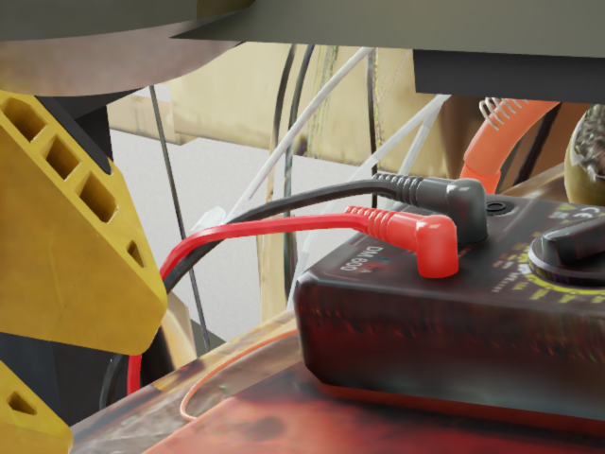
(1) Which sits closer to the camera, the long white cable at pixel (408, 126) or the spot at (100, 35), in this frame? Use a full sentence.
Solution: Between the long white cable at pixel (408, 126) and the spot at (100, 35), the lens is nearest to the spot at (100, 35).
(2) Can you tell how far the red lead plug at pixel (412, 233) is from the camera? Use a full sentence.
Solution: Along the camera's viewing axis, the red lead plug at pixel (412, 233) is 21.2 inches out.
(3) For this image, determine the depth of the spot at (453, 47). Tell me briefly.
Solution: The camera depth at the spot at (453, 47) is 12.7 inches.
